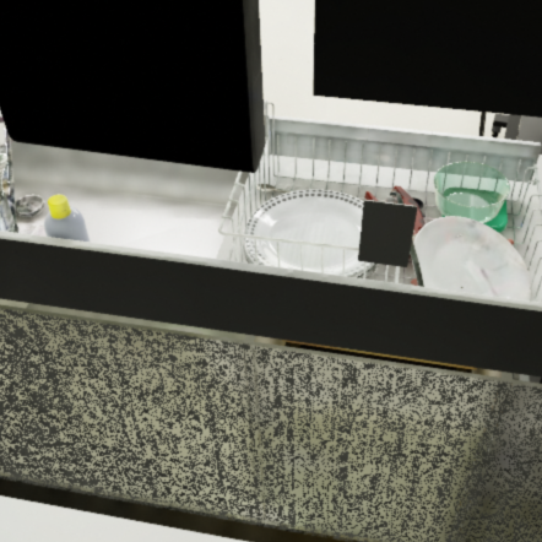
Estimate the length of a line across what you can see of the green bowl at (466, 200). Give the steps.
Actual size ≈ 14.4 cm
Opposite edges: (434, 184), (507, 197)
Size in the image = sqrt((507 - 434)^2 + (197 - 184)^2) = 74 px
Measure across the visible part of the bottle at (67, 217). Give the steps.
Actual size ≈ 6.2 cm
Opposite edges: (46, 215), (84, 219)
Size in the image = sqrt((84 - 46)^2 + (219 - 215)^2) = 38 px
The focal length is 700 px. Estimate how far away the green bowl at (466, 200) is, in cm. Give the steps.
Depth = focal length * actual size / size in the image = 700 * 14.4 / 74 = 136.2 cm
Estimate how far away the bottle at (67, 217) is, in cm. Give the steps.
Depth = focal length * actual size / size in the image = 700 * 6.2 / 38 = 114.2 cm
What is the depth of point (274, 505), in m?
1.64
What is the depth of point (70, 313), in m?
2.22
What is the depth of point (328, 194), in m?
1.38
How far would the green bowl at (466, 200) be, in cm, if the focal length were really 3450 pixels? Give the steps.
Depth = focal length * actual size / size in the image = 3450 * 14.4 / 74 = 671.4 cm
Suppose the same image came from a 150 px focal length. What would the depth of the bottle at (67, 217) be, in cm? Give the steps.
Depth = focal length * actual size / size in the image = 150 * 6.2 / 38 = 24.5 cm
